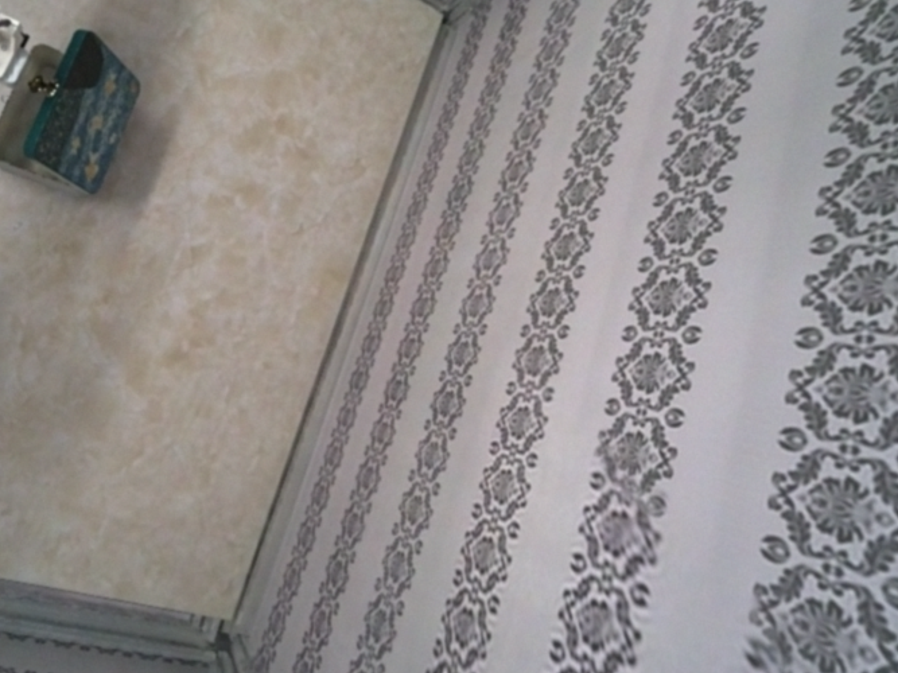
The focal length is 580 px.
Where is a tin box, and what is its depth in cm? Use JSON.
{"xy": [93, 115], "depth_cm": 73.2}
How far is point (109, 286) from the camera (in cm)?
83.4
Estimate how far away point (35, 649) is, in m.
0.772
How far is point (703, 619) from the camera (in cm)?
32.5
